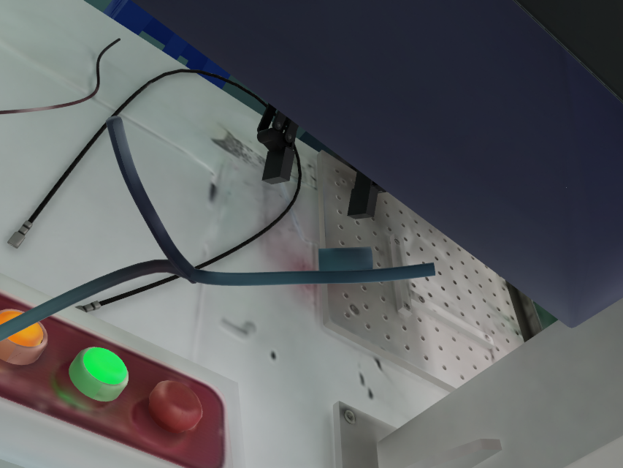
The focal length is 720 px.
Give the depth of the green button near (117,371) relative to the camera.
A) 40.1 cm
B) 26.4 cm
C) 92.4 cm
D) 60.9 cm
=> A
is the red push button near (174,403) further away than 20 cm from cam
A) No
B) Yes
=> B
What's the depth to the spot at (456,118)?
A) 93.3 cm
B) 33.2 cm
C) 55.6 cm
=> B
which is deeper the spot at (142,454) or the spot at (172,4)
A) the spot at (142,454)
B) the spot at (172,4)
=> A
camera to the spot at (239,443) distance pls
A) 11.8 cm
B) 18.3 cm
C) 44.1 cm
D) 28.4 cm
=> C
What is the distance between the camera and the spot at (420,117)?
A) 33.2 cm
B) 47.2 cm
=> A
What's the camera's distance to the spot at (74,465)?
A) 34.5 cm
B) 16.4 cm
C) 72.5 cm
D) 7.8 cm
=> A
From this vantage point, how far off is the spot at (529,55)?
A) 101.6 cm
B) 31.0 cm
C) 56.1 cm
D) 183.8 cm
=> B
